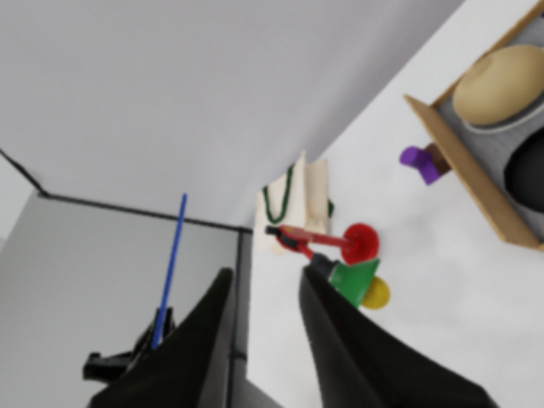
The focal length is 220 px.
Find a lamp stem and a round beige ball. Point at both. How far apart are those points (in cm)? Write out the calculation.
Lamp stem: at (288, 239), depth ≈ 33.5 cm
Round beige ball: at (514, 71), depth ≈ 19.4 cm
Gap across the image ≈ 23.9 cm
Depth gap = 33.5 − 19.4 = 14.1 cm
Total distance = √(gap across the image² + depth gap²) = √(23.9² + 14.1²) = 27.7 cm
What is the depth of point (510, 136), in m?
0.222
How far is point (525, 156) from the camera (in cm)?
22.0
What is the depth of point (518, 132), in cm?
21.7
